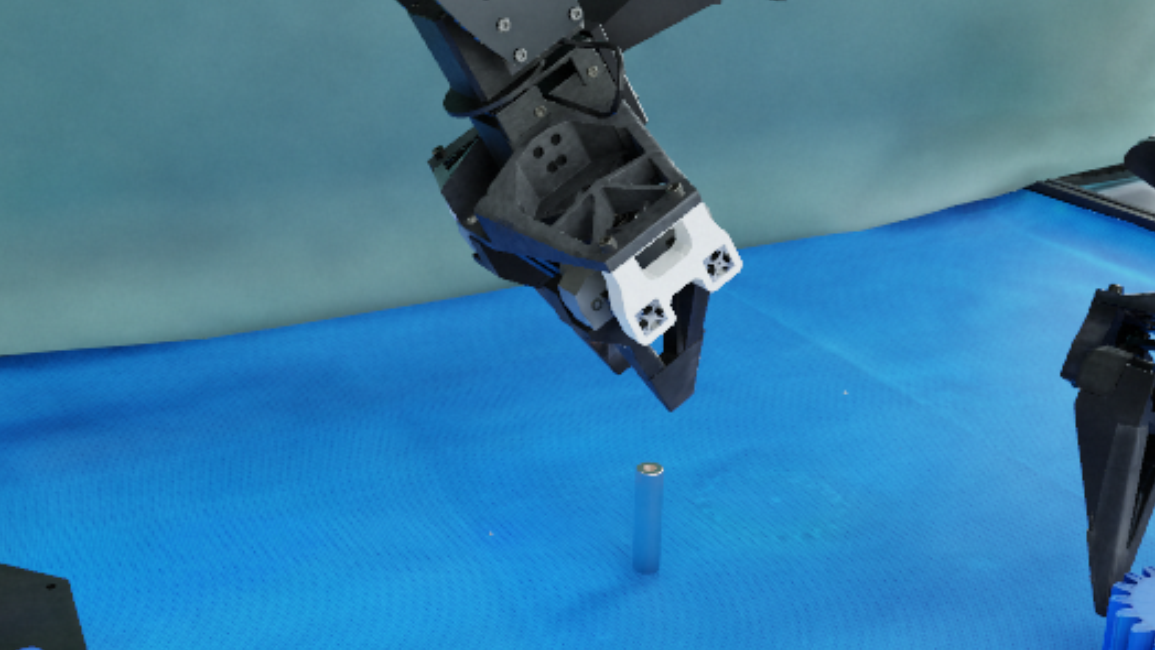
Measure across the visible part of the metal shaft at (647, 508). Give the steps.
Physical size: about 5.1 cm
Edges: (646, 574), (649, 462)
Size in the image = sqrt((649 - 646)^2 + (574 - 462)^2) = 112 px
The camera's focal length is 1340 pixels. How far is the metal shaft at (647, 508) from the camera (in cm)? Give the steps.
Depth = focal length * physical size / size in the image = 1340 * 5.1 / 112 = 61.0 cm
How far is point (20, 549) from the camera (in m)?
0.62
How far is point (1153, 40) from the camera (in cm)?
113.2
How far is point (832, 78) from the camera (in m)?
1.01
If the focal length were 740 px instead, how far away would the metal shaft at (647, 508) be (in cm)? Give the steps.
Depth = focal length * physical size / size in the image = 740 * 5.1 / 112 = 33.7 cm
